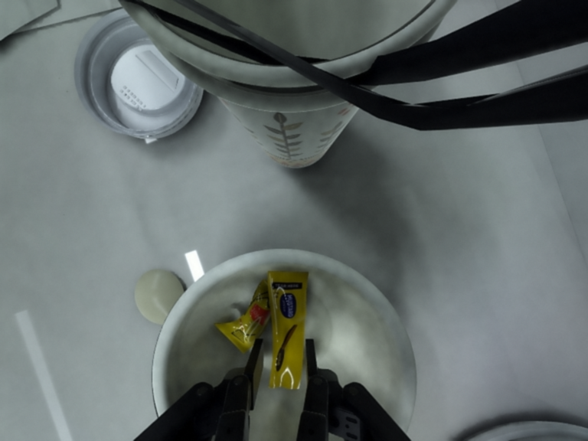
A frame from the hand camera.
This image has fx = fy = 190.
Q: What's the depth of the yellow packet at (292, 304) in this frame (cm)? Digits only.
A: 13.9
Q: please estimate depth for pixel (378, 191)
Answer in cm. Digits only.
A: 15.7
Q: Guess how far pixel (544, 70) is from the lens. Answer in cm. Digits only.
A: 14.0
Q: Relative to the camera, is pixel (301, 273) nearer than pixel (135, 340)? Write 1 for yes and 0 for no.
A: 1
